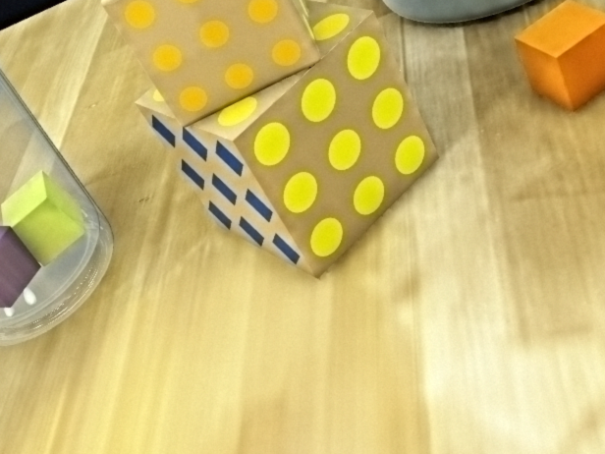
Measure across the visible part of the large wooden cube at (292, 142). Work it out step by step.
Real size ≈ 9.6 cm
Edges: (203, 204), (400, 70)
Size in the image = sqrt((400 - 203)^2 + (204 - 70)^2) = 238 px
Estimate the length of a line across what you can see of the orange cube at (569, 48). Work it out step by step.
Real size ≈ 3.5 cm
Edges: (545, 14), (600, 92)
Size in the image = sqrt((600 - 545)^2 + (92 - 14)^2) = 95 px
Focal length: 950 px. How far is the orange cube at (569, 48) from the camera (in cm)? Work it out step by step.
Distance = focal length * real size / size in the image = 950 * 3.5 / 95 = 35.0 cm
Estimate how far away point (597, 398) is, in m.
0.264
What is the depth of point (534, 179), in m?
0.336
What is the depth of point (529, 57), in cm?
35.3
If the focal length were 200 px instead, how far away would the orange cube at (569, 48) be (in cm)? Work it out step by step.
Distance = focal length * real size / size in the image = 200 * 3.5 / 95 = 7.4 cm
